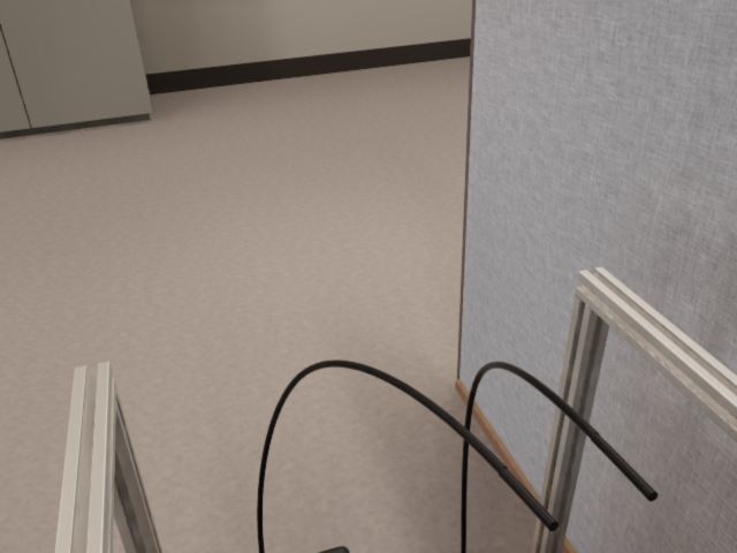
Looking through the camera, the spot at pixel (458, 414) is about 1.25 meters away.
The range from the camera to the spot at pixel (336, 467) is 1.15 meters.
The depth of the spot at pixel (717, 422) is 0.37 meters.
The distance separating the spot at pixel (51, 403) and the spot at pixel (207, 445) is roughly 0.36 meters.
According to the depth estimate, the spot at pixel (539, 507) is 0.23 meters from the camera.
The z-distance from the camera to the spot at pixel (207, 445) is 1.20 meters.
